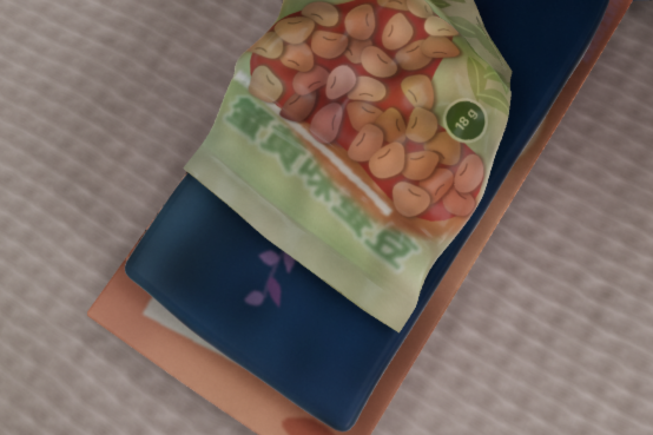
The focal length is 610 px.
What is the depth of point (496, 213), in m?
0.20
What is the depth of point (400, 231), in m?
0.16
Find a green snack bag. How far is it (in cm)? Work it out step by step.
Pixel: (423, 103)
Endpoints: (246, 50), (483, 195)
Apparent span = sqrt((483 - 246)^2 + (195 - 50)^2) = 278 px
True span ≈ 7.8 cm
Depth = focal length * true span / apparent span = 610 * 7.8 / 278 = 17.1 cm
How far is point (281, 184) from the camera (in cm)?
17.2
